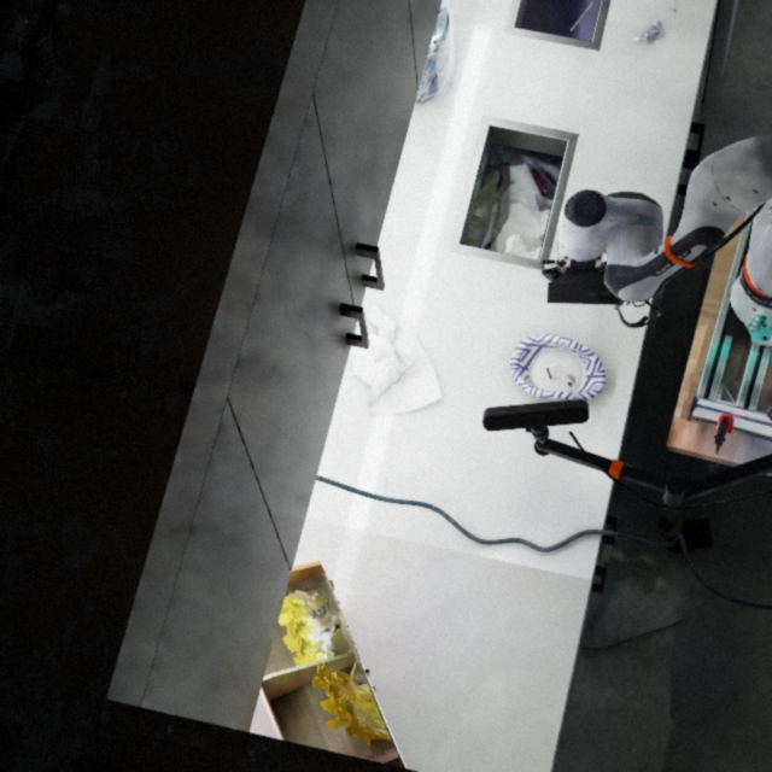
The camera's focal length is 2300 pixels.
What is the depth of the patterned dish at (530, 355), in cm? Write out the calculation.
Physical span ≈ 17.1 cm
Opposite edges: (510, 365), (604, 368)
Span in pixels = √((604 - 510)² + (368 - 365)²) = 94 px
Distance = focal length · physical span / span in pixels = 2300 · 17.1 / 94 = 418.4 cm
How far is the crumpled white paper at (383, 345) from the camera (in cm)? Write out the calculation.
Physical span ≈ 21.0 cm
Opposite edges: (370, 309), (409, 411)
Span in pixels = √((409 - 370)² + (411 - 309)²) = 109 px
Distance = focal length · physical span / span in pixels = 2300 · 21.0 / 109 = 443.1 cm
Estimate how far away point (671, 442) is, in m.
4.29
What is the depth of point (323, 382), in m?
3.44
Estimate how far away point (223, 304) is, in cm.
263.6
